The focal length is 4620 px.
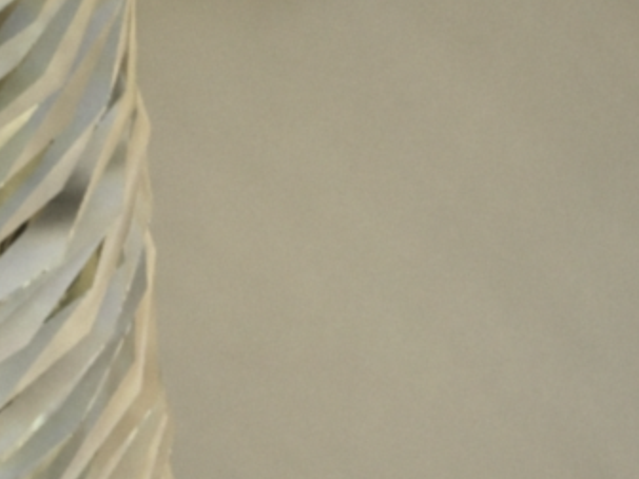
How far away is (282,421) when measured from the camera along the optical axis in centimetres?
72.9

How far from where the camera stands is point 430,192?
753 millimetres

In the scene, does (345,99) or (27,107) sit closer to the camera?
(27,107)

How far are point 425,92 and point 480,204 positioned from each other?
0.024 meters

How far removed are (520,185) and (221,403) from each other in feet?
0.209

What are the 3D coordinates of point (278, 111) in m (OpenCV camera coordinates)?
(-0.007, -0.021, 0.763)

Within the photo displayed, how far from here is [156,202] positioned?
0.753m

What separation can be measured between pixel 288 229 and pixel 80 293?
0.798 ft

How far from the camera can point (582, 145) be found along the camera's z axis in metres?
0.758

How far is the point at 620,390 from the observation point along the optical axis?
73.1 cm

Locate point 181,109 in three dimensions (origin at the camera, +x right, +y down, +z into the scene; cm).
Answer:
(-2.3, -2.2, 76.3)

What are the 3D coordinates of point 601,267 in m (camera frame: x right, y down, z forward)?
(0.045, 0.004, 0.744)

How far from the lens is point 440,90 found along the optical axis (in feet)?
2.509

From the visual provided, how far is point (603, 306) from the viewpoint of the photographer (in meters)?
0.740

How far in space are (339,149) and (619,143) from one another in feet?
0.150

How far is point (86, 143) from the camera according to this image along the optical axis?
0.484 metres

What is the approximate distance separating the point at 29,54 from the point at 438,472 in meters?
0.267

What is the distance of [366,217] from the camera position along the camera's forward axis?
29.55 inches

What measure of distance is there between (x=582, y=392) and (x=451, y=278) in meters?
0.030
